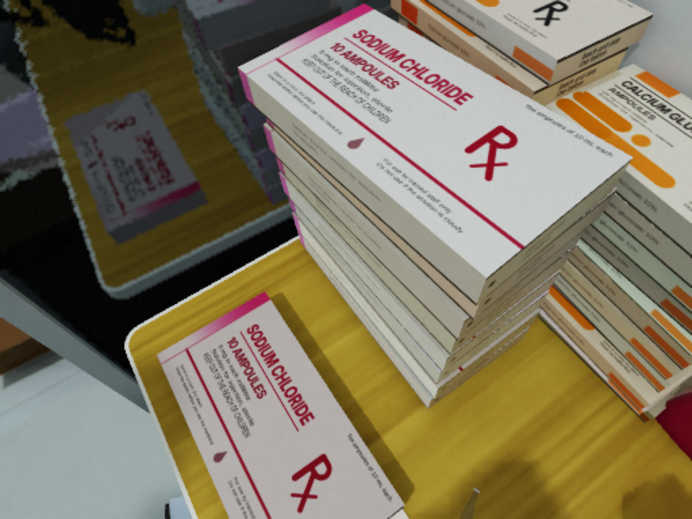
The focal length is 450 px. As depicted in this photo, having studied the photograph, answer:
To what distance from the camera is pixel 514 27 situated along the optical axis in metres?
0.264

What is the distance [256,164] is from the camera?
0.413 meters

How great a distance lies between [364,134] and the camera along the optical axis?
0.822 feet

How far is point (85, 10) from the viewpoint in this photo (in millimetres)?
260

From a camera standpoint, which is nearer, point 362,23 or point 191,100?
point 362,23

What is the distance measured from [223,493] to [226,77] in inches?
12.11

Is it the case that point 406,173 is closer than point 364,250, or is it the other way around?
point 406,173

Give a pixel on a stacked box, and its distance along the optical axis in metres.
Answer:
[295,161], 0.329 metres

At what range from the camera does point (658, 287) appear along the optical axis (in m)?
0.263

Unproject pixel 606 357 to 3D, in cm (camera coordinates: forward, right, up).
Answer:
(34.1, 19.7, -7.4)

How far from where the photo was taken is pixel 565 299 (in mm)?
369

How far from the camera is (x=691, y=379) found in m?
0.361

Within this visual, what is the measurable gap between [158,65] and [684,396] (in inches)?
17.56

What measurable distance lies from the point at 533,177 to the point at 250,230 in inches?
12.40

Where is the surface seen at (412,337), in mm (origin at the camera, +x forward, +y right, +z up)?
(325, 48, -56)

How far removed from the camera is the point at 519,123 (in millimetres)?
247

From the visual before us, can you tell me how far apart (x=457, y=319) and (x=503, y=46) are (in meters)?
0.168

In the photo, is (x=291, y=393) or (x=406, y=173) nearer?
(x=406, y=173)

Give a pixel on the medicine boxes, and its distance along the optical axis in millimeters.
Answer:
[648,345], 295 millimeters
